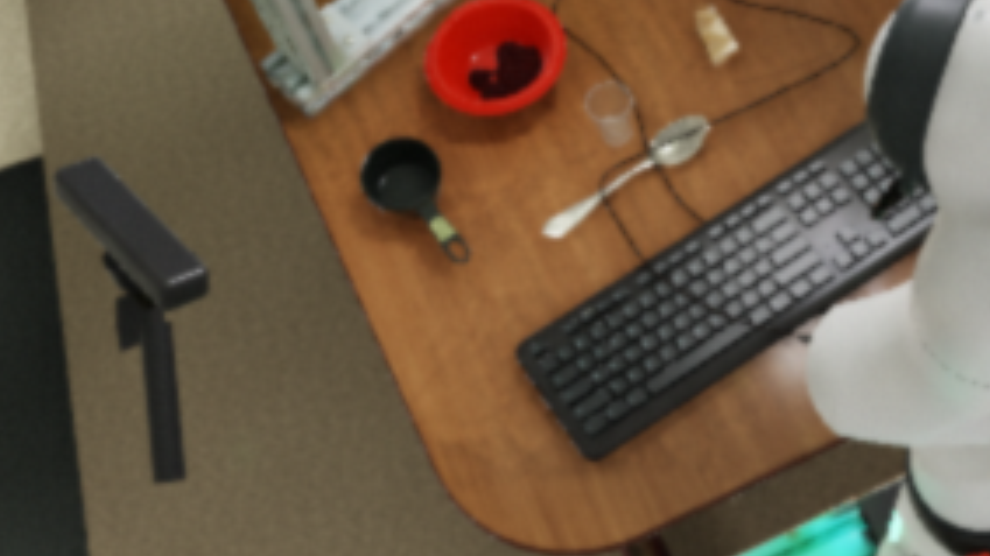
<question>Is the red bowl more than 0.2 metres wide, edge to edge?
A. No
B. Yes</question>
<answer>A</answer>
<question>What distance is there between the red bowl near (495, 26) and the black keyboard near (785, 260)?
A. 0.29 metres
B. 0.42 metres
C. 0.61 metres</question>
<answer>B</answer>
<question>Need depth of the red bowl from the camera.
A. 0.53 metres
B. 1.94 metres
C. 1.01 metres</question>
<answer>B</answer>
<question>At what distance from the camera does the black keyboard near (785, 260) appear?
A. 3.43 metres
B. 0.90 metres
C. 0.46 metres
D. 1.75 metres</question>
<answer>D</answer>
